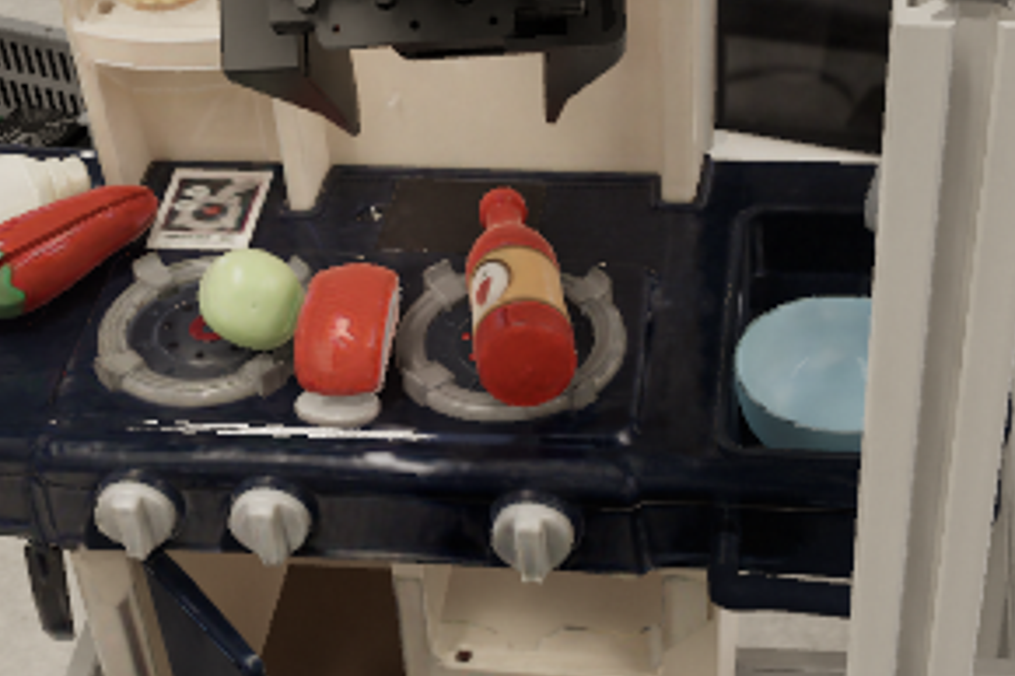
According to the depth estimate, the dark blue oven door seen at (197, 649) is 28in from the camera.
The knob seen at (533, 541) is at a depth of 26in.
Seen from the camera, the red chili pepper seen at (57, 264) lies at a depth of 29in.
